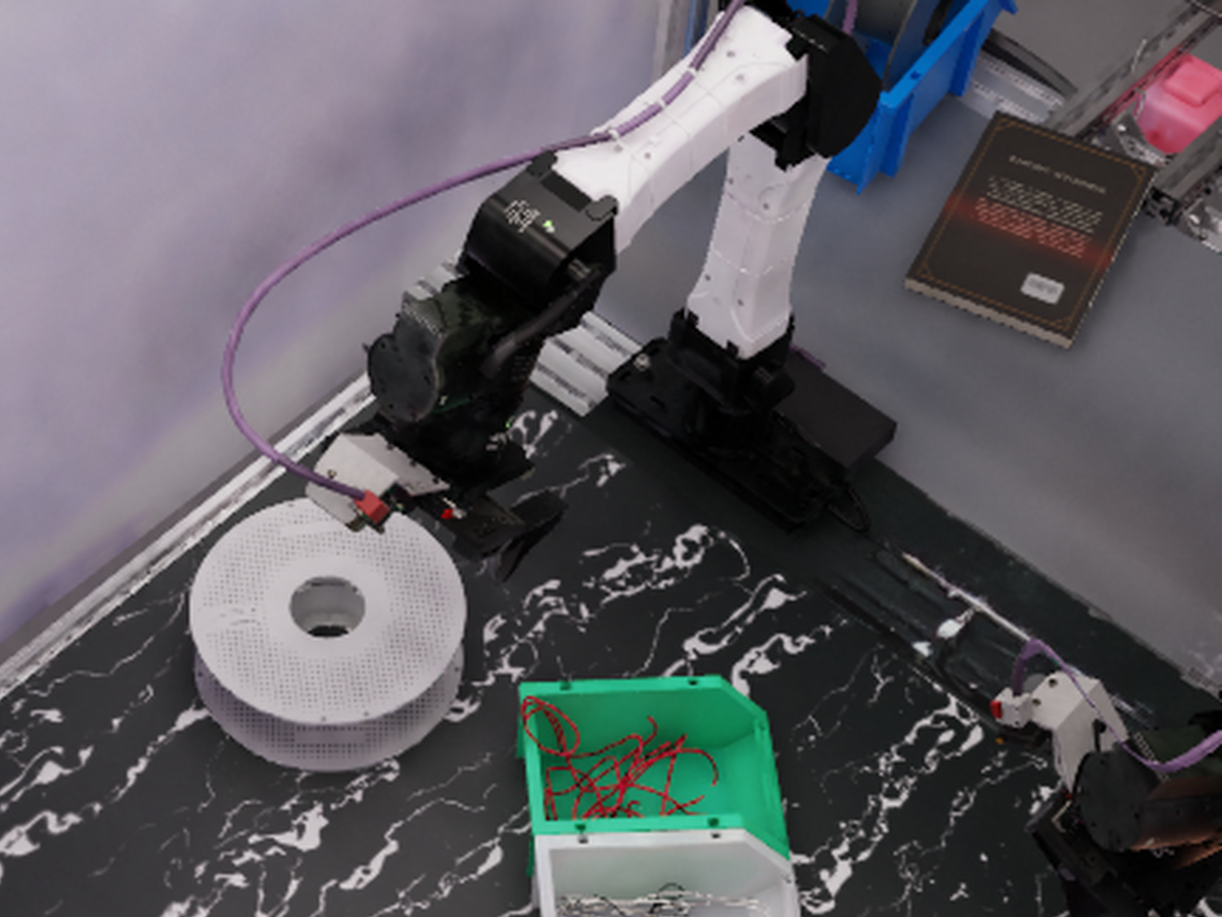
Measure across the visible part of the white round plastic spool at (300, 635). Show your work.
True span ≈ 19.4 cm
Edges: (192, 635), (463, 635)
Apparent span = 463 - 192 = 271 px
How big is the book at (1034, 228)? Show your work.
True span ≈ 14.6 cm
Edges: (953, 188), (1111, 267)
Apparent span = √((1111 - 953)² + (267 - 188)²) = 177 px
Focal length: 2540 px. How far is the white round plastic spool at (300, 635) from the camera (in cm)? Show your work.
Distance from the camera = focal length × true span / apparent span = 2540 × 19.4 / 271 = 181.8 cm
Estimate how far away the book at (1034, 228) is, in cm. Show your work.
Distance from the camera = focal length × true span / apparent span = 2540 × 14.6 / 177 = 209.5 cm
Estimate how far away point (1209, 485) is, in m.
1.98
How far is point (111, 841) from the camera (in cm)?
179.9
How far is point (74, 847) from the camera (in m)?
1.80
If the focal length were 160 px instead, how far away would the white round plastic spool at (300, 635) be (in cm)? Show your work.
Distance from the camera = focal length × true span / apparent span = 160 × 19.4 / 271 = 11.5 cm
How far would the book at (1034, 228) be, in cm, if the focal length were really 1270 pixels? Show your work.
Distance from the camera = focal length × true span / apparent span = 1270 × 14.6 / 177 = 104.8 cm
